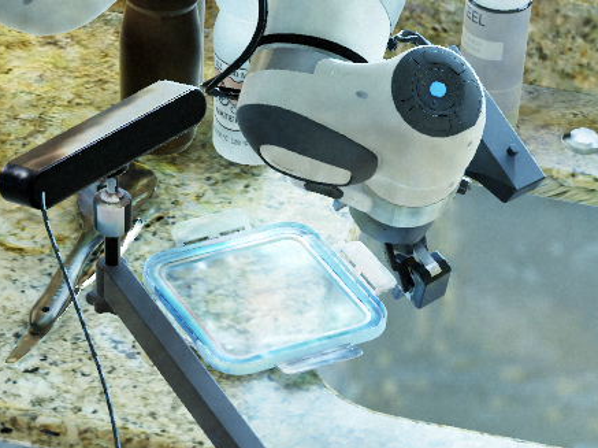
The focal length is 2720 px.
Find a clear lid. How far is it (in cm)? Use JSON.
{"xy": [253, 303], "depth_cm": 230.5}
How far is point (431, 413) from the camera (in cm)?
261.5
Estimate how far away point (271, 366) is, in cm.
224.0
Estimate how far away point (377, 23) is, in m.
2.001
